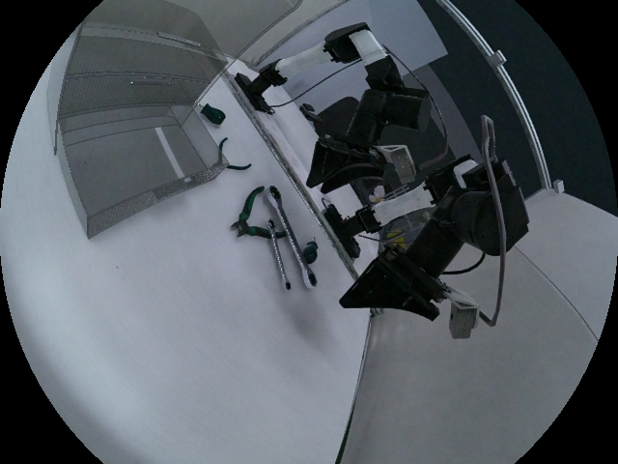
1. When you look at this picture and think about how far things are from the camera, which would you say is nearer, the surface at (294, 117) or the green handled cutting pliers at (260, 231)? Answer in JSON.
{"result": "green handled cutting pliers at (260, 231)"}
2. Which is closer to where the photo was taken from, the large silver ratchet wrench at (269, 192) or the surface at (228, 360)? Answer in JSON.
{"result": "surface at (228, 360)"}
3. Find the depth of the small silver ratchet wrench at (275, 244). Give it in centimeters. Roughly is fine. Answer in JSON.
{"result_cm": 40}
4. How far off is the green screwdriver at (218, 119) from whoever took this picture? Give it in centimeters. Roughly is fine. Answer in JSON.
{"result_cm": 40}
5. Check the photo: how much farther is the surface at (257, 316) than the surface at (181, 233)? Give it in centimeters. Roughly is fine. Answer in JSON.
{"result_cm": 5}
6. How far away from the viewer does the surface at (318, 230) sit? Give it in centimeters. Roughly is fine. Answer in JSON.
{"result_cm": 61}
